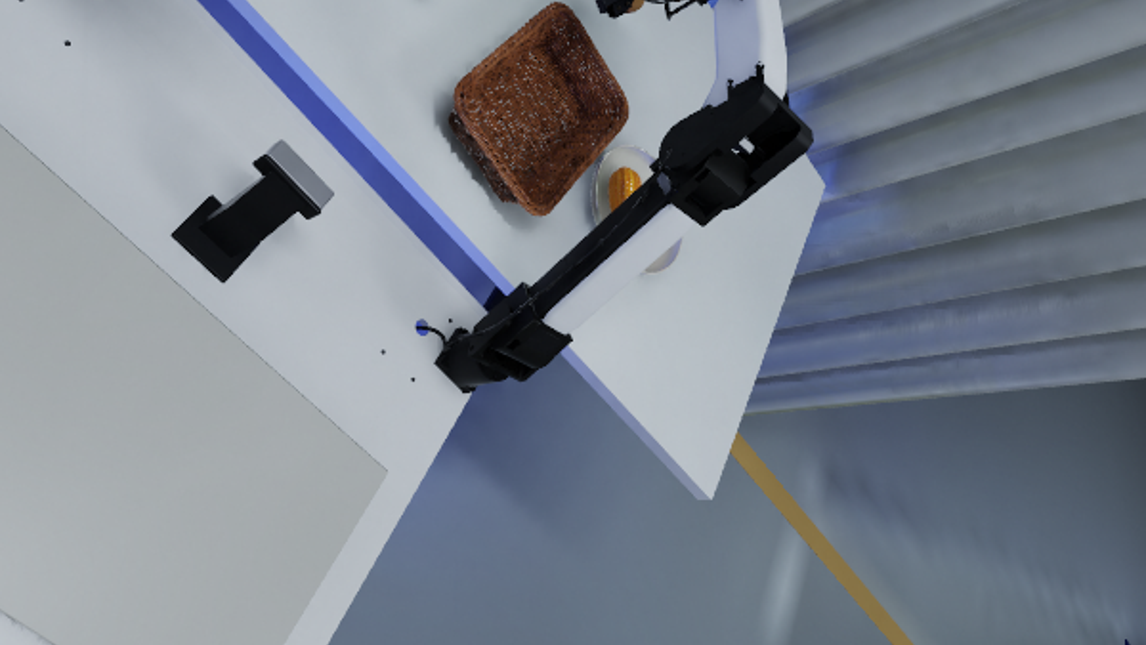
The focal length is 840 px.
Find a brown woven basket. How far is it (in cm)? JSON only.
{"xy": [543, 41], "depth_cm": 115.7}
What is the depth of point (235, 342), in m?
0.77
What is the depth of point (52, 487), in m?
0.64
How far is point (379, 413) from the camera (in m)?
0.90
